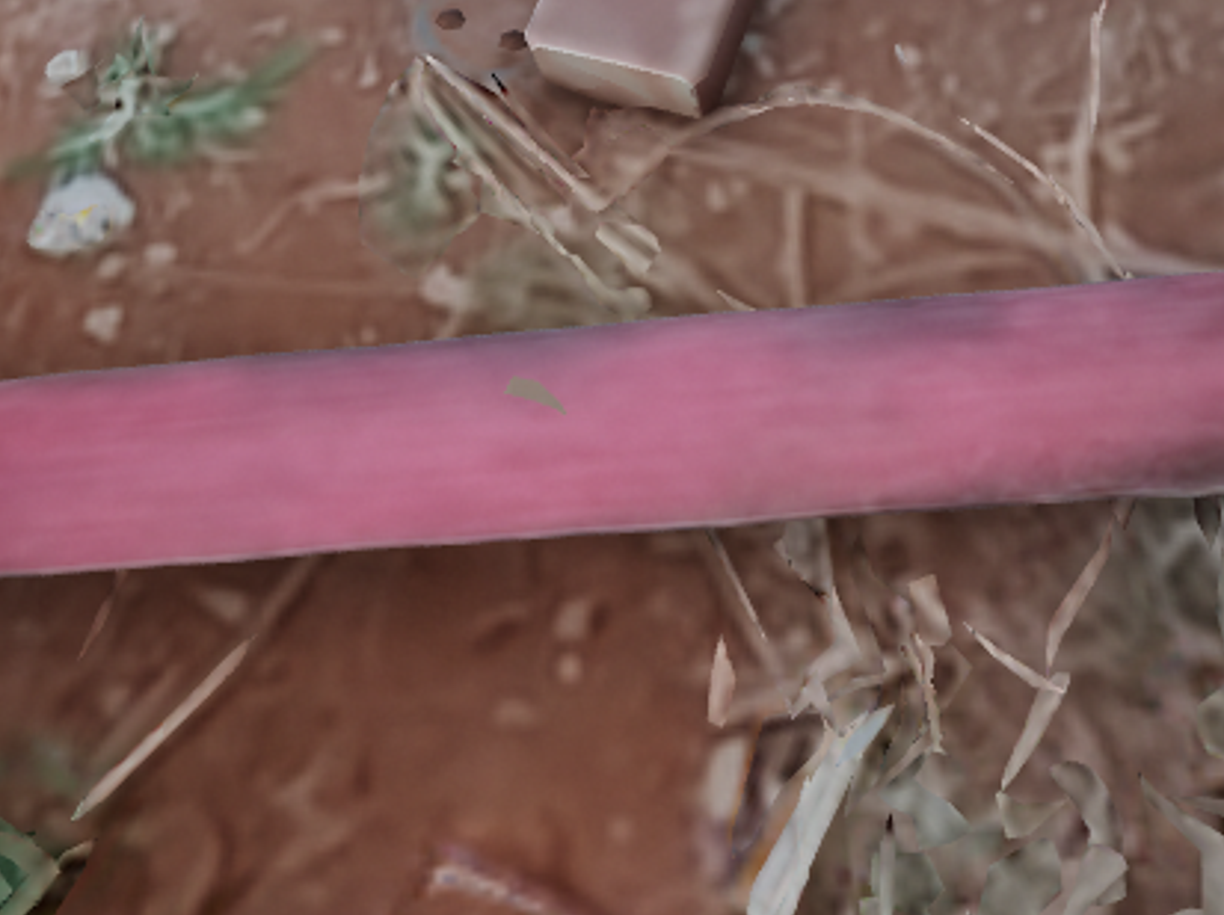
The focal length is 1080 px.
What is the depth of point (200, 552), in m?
0.204
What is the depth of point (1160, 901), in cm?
20.4
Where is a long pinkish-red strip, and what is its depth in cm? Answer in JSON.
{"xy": [884, 410], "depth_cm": 18.9}
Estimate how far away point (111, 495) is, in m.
0.204
